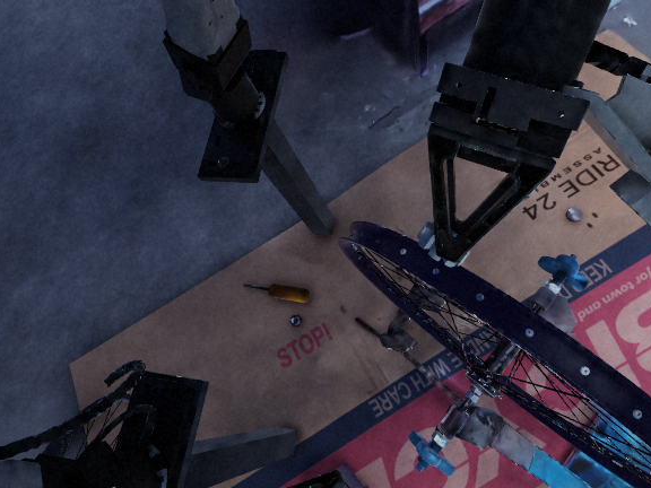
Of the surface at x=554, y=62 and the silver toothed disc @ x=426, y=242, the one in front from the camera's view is the surface at x=554, y=62.
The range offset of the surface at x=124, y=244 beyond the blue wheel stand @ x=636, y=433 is eighty-six centimetres.
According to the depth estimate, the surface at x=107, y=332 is one hundred four centimetres from the camera.
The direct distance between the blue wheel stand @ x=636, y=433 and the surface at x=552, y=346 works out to seven centimetres.
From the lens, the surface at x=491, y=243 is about eighty-five centimetres away.
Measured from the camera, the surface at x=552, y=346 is twenty-eight centimetres away.
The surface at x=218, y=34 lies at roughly forty-one centimetres from the camera.
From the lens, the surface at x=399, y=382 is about eighty-one centimetres away.
